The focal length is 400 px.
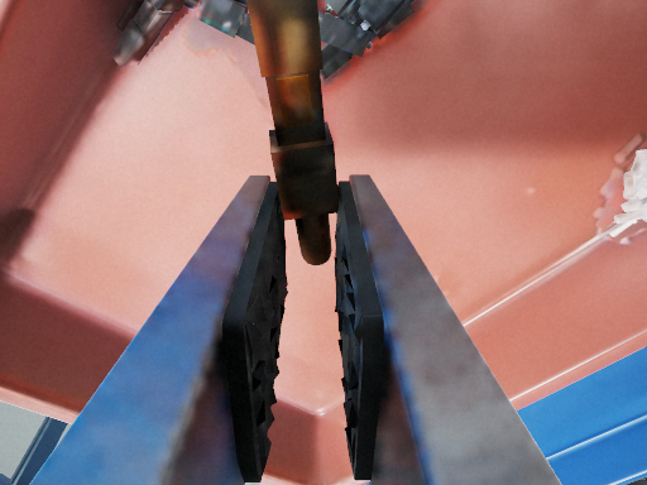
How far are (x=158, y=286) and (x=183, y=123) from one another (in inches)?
3.63

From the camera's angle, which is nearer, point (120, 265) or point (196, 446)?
point (196, 446)

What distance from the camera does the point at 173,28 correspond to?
0.456 ft

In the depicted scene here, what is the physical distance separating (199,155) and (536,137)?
0.14 metres

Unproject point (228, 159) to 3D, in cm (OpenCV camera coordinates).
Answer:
(-4.0, -3.5, 17.0)

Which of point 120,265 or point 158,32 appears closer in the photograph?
point 158,32

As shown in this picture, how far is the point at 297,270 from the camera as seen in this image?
8.25 inches

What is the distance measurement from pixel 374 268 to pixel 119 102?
0.486 feet

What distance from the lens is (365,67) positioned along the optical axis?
0.496 ft

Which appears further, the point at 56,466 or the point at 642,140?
the point at 642,140

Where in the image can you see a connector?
(305, 188)

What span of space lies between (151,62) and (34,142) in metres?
0.05

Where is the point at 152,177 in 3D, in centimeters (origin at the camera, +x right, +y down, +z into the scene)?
(-7.4, -2.8, 17.3)

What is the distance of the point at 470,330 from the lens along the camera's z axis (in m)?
0.24

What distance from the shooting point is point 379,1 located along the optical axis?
0.416 ft

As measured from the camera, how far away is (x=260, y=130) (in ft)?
0.54

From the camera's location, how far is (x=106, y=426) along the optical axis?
2.6 cm

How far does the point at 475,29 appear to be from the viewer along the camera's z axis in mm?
146
